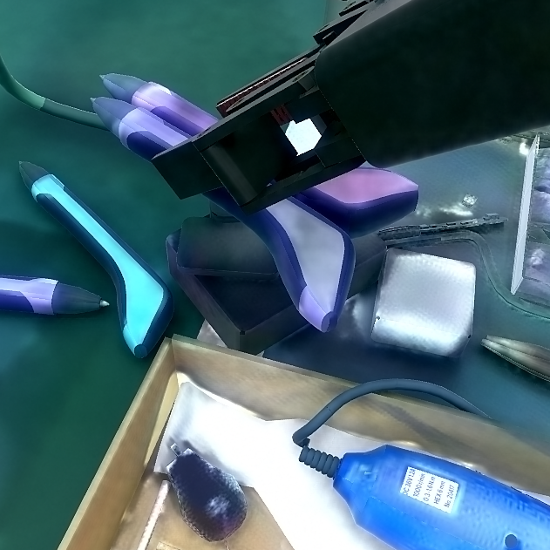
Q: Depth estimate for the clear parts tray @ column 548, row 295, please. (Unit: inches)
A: 17 inches
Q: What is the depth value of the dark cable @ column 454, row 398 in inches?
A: 14 inches
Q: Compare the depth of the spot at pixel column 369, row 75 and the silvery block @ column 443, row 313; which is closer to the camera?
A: the spot at pixel column 369, row 75
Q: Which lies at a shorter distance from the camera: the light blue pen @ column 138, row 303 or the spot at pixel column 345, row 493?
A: the spot at pixel column 345, row 493
